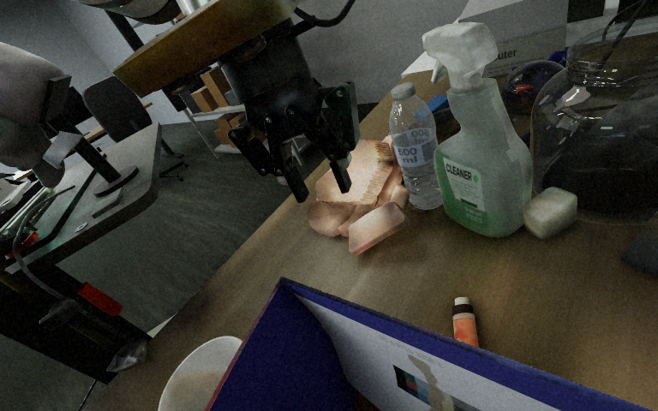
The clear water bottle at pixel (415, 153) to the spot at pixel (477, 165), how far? I'd say 97 mm.
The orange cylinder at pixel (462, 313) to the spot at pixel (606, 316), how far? I'd say 129 mm.
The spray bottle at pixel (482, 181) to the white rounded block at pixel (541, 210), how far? I'd say 84 mm.
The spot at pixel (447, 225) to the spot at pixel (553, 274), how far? I'd say 143 mm.
